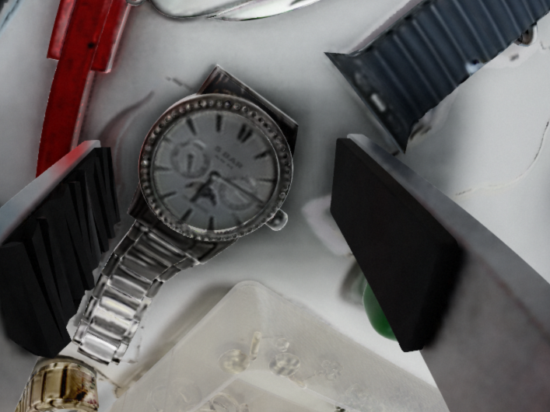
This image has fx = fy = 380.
distance camera to the dark blue watch strap at x=460, y=22: 0.081m
camera range to the silver watch at x=196, y=179: 0.086m
more remote of the gold watch at x=42, y=386 and the surface at x=475, y=240: the gold watch at x=42, y=386
far object the surface at x=113, y=323 vs the surface at x=110, y=21: the surface at x=113, y=323
closer one (the surface at x=440, y=346, the surface at x=59, y=53): the surface at x=440, y=346
depth to the surface at x=111, y=18: 0.074m
camera depth of the surface at x=185, y=136: 0.081m
measured distance the silver watch at x=196, y=179 to the gold watch at x=42, y=386: 0.101m
